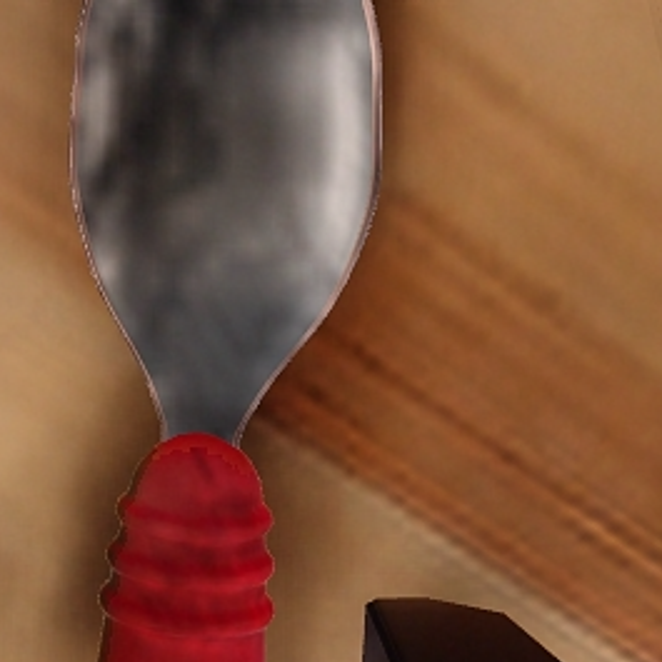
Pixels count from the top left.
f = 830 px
gripper-frame up/down to the spoon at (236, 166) (inches)	up 2.0
pixel (378, 131) left-right relation to gripper	right
pre-approach end effector alignment for pixel (201, 193) (inches)	right 0.1 and up 1.9
